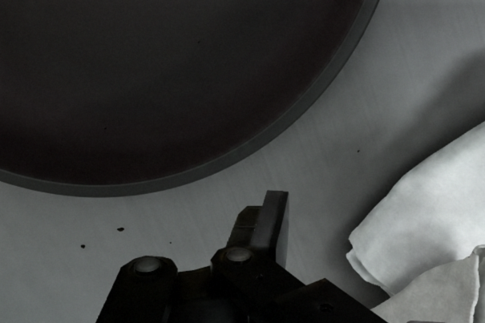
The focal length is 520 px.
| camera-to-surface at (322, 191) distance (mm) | 328 |
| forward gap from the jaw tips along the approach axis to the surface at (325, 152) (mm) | 149 |
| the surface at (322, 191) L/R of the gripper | left |
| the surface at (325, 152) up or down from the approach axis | down |
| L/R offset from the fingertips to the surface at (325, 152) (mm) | left: 33 |
